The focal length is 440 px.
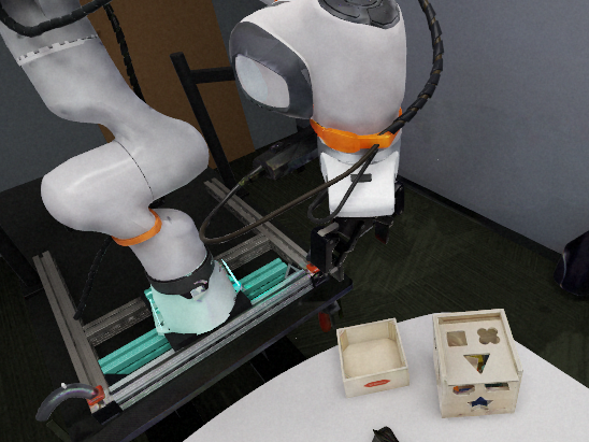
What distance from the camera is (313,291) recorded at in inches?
39.84

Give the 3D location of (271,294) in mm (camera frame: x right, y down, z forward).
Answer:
(-39, 161, 994)

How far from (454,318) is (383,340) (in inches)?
8.03

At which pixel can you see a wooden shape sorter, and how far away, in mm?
(482,326), 789 mm

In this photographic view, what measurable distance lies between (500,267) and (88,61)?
1.920 metres

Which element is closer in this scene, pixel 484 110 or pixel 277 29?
pixel 277 29

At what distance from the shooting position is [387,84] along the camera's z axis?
38.1 cm

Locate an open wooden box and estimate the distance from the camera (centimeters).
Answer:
[370, 345], 96.8 centimeters

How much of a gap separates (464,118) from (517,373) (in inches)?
65.42

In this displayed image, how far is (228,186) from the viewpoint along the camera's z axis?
1.383m

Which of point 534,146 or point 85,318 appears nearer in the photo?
point 85,318

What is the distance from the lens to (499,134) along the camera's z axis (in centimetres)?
195.0

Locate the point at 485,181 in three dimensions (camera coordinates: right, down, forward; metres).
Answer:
(0.993, -0.206, 2.153)

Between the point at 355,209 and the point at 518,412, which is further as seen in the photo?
the point at 518,412

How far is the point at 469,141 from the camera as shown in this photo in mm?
2132

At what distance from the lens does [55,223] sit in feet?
4.843

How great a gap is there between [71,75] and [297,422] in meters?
0.691

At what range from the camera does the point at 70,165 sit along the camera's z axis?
0.729 metres

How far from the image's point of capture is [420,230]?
239.2 centimetres
